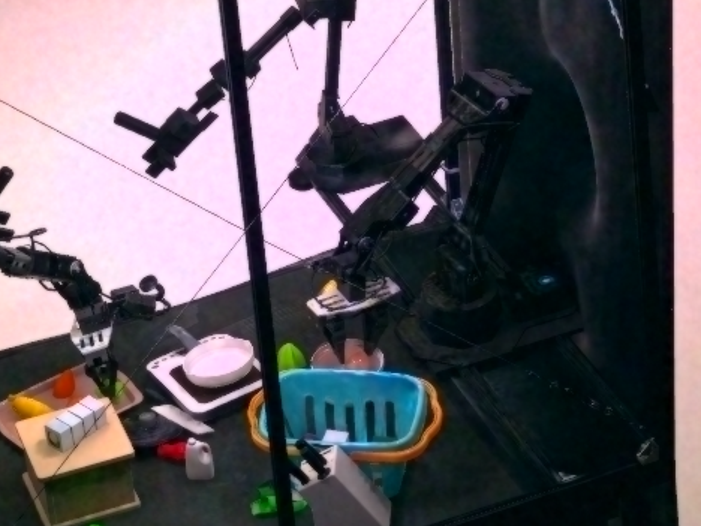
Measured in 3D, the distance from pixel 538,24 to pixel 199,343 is 0.8 meters.
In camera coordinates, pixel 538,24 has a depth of 4.3 meters.
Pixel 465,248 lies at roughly 4.4 meters from the camera.
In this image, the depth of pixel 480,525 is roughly 4.2 meters.
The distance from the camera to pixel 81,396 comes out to 4.4 meters.
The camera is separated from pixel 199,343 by 4.5 meters.
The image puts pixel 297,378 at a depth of 4.3 meters.
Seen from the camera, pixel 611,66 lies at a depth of 4.0 meters.
